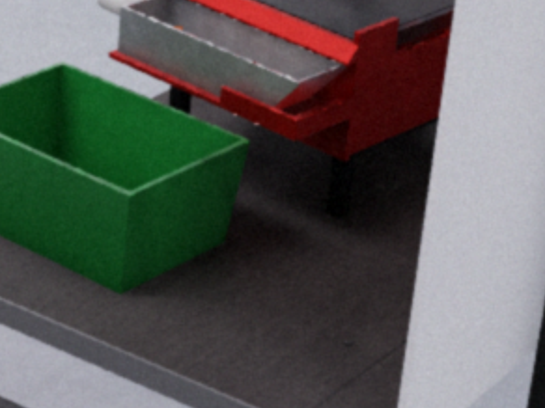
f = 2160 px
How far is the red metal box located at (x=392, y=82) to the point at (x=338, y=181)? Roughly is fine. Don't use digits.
eight centimetres
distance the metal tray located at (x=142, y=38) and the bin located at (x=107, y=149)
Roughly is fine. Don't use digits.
eight centimetres
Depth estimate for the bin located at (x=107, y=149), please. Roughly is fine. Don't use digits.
one hundred fifty-six centimetres
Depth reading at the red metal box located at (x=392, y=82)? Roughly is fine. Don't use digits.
one hundred fifty-four centimetres
